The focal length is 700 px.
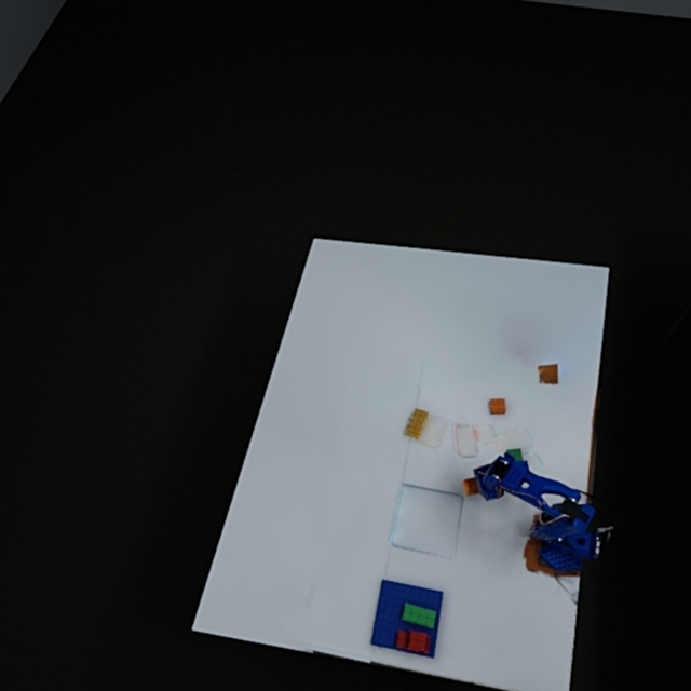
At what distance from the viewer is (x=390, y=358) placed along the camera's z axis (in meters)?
1.680

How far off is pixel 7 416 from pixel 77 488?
0.410m

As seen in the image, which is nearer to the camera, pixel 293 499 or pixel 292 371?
pixel 293 499

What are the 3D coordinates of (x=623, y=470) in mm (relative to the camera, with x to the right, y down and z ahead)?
(892, 400, 2242)

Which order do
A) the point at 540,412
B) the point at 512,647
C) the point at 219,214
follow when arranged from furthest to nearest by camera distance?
the point at 219,214
the point at 540,412
the point at 512,647

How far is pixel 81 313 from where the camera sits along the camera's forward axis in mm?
2680

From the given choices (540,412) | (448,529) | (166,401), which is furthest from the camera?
(166,401)

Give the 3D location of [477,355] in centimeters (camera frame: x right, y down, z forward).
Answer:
(31.5, 2.4, 166.5)

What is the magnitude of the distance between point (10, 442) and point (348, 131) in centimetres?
180.8

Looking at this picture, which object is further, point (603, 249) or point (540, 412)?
point (603, 249)

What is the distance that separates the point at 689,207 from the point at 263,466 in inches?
79.18

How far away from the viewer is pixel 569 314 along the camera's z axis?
5.554 feet

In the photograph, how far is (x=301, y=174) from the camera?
9.499 ft

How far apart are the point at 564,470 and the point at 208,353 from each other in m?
1.441

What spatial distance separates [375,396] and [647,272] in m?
1.434

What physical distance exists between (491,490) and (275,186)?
73.70 inches

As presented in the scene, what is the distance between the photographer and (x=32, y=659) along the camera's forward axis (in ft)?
7.007

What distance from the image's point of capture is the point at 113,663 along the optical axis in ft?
6.926

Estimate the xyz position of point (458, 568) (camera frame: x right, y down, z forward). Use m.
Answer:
(0.235, 0.464, 1.453)

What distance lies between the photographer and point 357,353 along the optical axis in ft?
5.557

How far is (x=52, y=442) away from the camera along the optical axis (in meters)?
2.451

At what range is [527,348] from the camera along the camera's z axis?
1663mm
